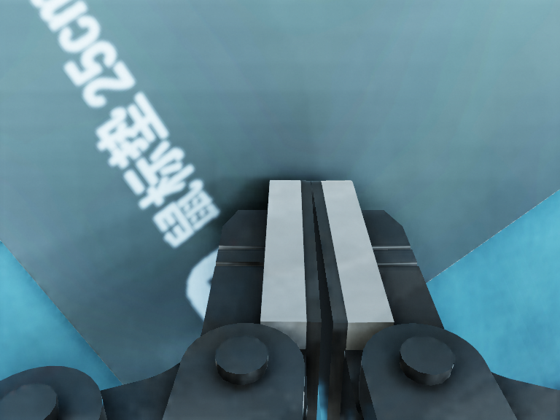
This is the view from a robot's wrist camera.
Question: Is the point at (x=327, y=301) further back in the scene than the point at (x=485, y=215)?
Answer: No.

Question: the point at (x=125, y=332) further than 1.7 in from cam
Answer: Yes.

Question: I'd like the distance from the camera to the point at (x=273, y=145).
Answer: Roughly 3.8 in.

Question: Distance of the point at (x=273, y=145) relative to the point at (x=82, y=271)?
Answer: About 1.5 in apart.

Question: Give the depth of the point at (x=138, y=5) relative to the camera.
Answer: I'd say 3.3 in.

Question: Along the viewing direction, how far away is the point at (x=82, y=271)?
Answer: About 3.6 in.

